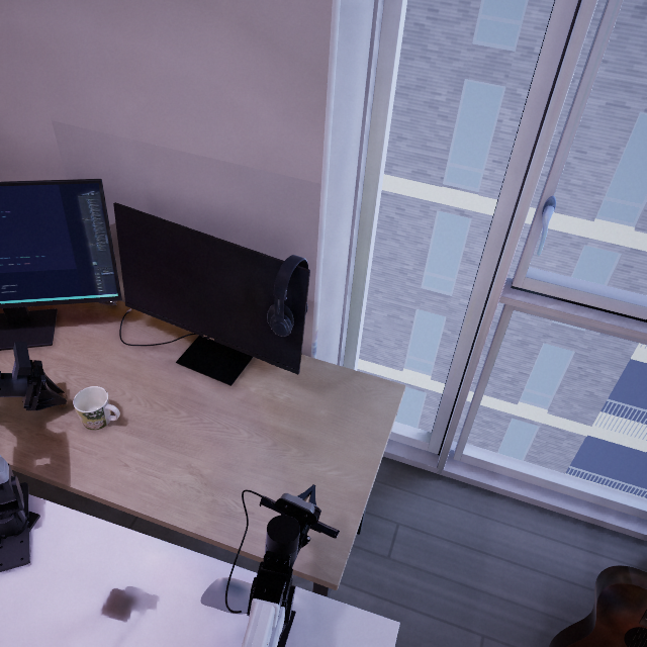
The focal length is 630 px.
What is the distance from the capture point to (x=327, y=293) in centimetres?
174.2

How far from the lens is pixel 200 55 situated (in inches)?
52.14

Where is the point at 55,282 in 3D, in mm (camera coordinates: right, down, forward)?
(-707, -108, 1666)

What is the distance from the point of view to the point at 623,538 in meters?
2.25

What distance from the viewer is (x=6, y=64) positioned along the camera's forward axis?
1.51m

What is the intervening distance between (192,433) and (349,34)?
3.238ft

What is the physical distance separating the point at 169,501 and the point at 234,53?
3.237ft

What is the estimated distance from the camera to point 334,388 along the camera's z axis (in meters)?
1.71

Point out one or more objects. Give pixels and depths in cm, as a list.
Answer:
- black monitor (185, 279): 158.8 cm
- floral coffee cup (99, 409): 152.6 cm
- black headphones (284, 326): 147.4 cm

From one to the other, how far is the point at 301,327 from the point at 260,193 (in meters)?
0.33

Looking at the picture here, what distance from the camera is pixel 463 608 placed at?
2043 millimetres

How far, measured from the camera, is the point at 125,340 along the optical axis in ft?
5.91

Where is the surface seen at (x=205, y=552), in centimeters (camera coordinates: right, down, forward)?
(-39.7, 77.1, 213.0)

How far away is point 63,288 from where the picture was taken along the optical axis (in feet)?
5.52

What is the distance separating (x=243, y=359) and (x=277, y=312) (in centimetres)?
35.3

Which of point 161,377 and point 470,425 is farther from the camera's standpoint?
point 470,425

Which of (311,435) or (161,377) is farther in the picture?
(161,377)
